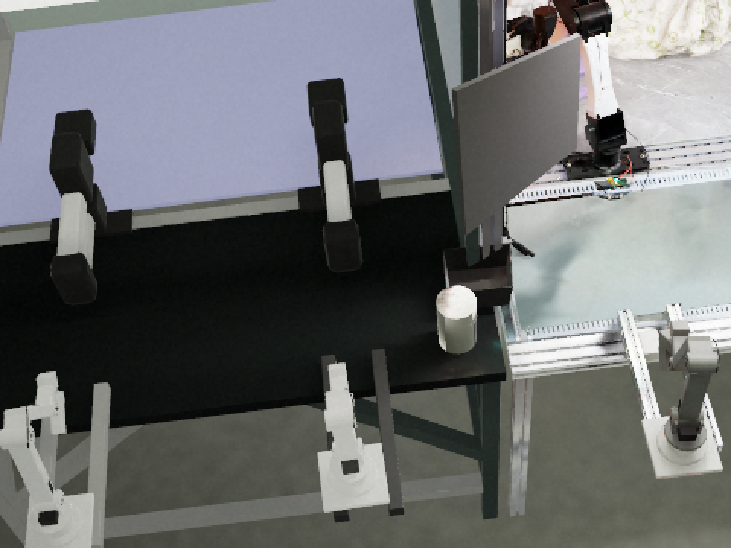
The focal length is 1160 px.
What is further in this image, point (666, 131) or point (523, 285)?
point (666, 131)

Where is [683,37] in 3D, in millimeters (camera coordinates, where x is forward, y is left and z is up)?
(2928, -806, 601)

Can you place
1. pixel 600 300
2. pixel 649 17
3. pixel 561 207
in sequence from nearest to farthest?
pixel 600 300
pixel 561 207
pixel 649 17

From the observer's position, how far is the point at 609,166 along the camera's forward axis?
2777 mm

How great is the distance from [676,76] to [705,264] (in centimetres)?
60.1

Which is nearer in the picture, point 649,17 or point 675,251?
point 675,251

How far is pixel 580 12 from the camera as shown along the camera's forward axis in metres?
2.596

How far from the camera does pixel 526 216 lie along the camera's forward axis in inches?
108.09

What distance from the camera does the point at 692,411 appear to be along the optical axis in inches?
87.07

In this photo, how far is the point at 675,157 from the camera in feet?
9.277

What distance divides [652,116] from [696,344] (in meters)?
0.955

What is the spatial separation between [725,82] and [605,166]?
44.6 cm

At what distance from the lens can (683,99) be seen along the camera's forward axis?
115.15 inches

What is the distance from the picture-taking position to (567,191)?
2781 millimetres

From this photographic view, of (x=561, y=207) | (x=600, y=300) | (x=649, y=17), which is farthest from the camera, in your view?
(x=649, y=17)

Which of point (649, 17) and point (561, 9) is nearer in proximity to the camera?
point (561, 9)

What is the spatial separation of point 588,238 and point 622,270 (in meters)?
0.117

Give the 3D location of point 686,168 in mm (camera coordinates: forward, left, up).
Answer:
(2787, -774, 255)

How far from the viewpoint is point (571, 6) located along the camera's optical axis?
261.6cm

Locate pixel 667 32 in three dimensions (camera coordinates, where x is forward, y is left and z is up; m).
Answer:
(2.951, -0.773, 0.617)

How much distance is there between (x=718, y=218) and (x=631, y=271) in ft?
0.858

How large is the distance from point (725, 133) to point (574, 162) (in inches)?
15.23

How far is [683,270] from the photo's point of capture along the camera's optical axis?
2.616m
